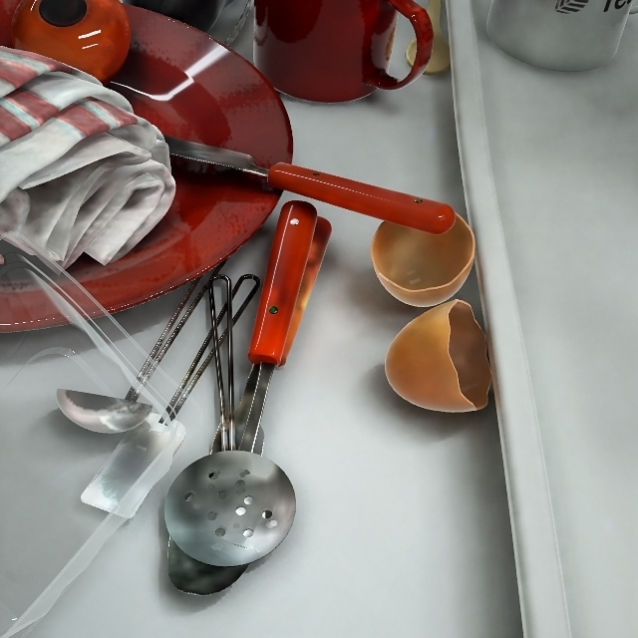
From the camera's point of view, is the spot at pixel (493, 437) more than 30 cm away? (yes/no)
yes
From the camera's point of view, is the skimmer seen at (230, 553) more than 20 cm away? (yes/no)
yes
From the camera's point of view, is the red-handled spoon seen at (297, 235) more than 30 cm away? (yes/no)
yes
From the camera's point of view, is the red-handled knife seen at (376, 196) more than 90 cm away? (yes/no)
no
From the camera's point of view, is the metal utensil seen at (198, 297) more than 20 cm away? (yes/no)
yes
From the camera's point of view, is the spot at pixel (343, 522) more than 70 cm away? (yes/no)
no
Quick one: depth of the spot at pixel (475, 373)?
39.2 cm
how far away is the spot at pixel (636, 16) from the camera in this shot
62.2 cm
